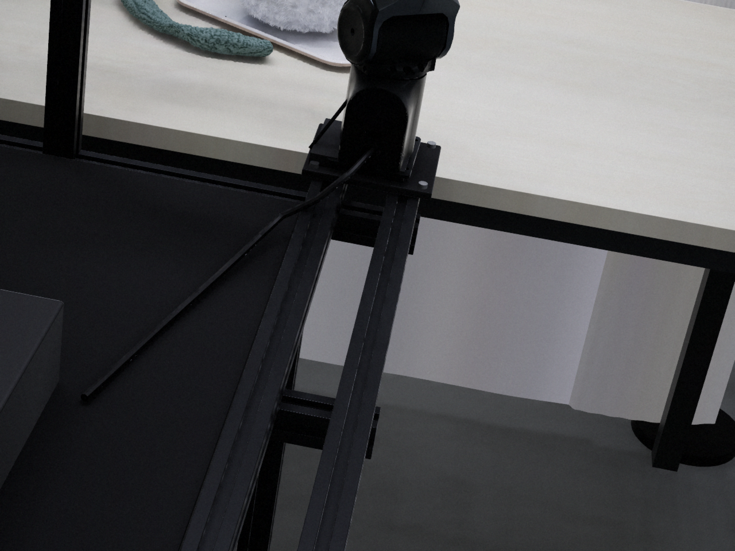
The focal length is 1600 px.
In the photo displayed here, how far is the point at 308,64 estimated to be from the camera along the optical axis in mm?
1826

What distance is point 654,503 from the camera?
245.4cm

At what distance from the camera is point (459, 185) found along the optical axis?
1622mm

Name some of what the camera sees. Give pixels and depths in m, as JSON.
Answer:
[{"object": "green scarf", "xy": [215, 39], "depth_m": 1.793}, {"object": "black cable", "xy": [151, 337], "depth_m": 1.257}]

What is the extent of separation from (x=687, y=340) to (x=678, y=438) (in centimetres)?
16.9

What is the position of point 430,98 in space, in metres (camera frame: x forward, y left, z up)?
(1.793, -0.071, 0.199)

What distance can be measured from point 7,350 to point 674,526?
152.9cm

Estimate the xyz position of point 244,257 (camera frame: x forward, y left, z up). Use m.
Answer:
(1.402, 0.108, 0.016)

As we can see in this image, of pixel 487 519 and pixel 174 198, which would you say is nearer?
pixel 174 198

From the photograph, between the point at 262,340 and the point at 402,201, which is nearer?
the point at 262,340

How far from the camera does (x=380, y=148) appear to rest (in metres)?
1.485

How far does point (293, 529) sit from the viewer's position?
2270 mm

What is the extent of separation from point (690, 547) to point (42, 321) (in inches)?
57.90

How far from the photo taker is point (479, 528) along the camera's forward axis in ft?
7.662

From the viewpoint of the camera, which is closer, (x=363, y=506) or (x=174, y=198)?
(x=174, y=198)

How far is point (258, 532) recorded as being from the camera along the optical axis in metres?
1.551

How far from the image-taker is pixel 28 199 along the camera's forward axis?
4.707 feet

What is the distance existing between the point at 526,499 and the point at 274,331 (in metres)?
1.224
